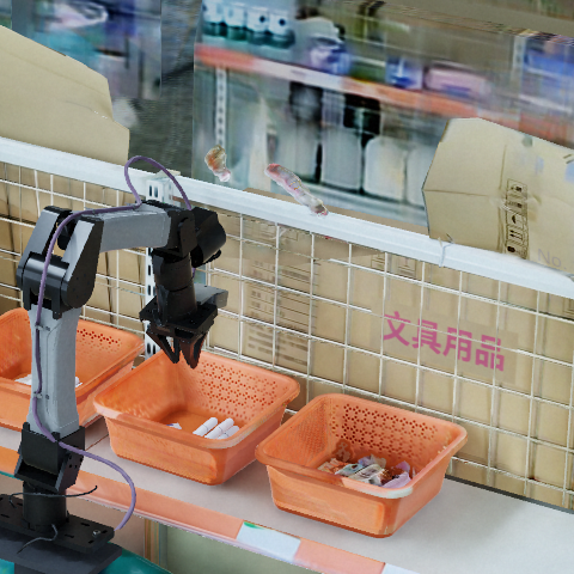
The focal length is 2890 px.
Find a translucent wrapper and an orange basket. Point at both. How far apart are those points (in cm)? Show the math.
Translucent wrapper: at (316, 207), depth ≈ 428.7 cm
Orange basket: at (362, 434), depth ≈ 434.2 cm
Gap in the image plane ≈ 34.8 cm
Depth gap = 434.2 - 428.7 = 5.5 cm
Straight-line distance = √(gap in the image plane² + depth gap²) = √(34.8² + 5.5²) = 35.2 cm
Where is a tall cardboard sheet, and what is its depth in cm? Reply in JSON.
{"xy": [16, 78], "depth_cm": 453.8}
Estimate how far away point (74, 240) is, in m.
3.959
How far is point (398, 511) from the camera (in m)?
4.130
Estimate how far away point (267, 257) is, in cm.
437.4
